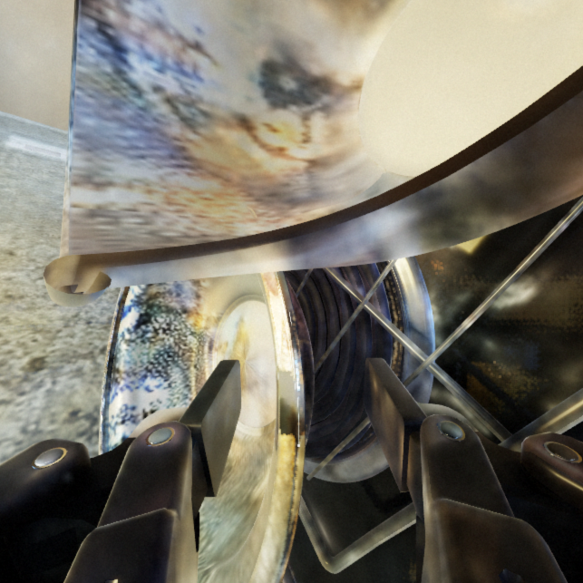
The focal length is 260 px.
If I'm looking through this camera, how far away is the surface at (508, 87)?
Roughly 8.9 centimetres.
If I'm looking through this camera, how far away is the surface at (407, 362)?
Roughly 14.2 centimetres.
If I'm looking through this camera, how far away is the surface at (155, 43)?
Roughly 11.0 centimetres.
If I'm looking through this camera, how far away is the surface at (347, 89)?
Roughly 13.8 centimetres.
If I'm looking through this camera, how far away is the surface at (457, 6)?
Roughly 9.9 centimetres.
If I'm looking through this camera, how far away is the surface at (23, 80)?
Roughly 71.2 centimetres.
